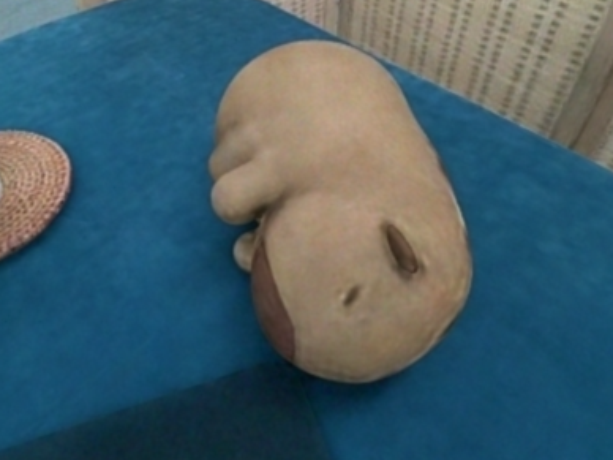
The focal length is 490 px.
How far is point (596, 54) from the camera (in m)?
0.586
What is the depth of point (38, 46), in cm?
56.5
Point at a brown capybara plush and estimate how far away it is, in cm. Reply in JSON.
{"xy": [389, 274], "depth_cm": 21.5}
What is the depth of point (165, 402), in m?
0.267
